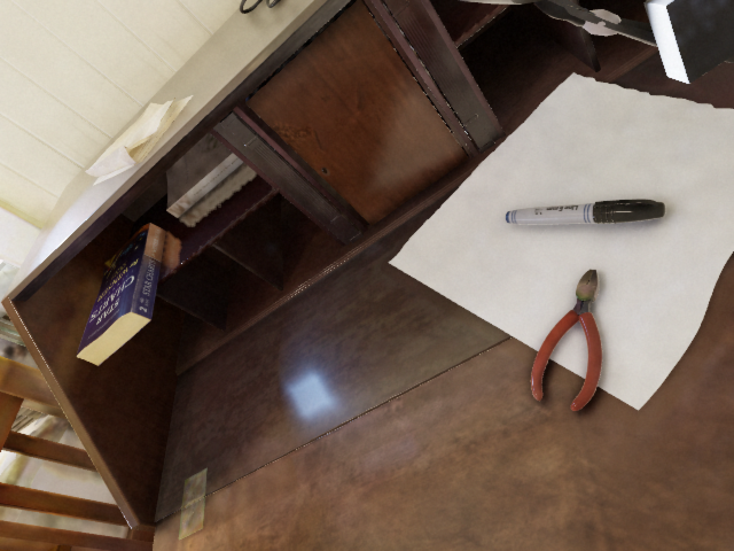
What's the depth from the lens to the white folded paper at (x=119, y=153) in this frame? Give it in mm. 495 millimeters.
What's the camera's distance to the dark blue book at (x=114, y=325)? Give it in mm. 547 millimeters.
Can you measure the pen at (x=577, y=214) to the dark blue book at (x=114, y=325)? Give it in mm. 529 millimeters.
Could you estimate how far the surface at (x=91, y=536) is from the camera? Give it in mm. 871 millimeters.
